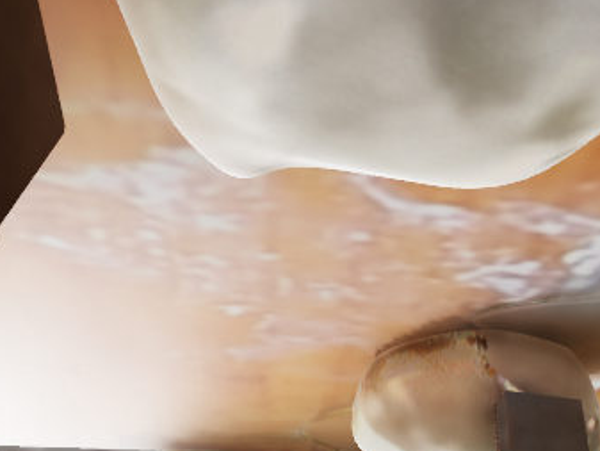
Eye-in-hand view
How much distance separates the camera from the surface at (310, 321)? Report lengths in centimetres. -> 21.6 cm
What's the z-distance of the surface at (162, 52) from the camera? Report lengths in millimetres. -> 87 mm
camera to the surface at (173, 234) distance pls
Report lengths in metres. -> 0.177 m
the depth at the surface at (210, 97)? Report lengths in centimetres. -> 8.9 cm
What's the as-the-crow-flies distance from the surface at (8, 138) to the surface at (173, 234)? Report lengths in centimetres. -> 9.4 cm
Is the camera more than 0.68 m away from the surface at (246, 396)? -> no
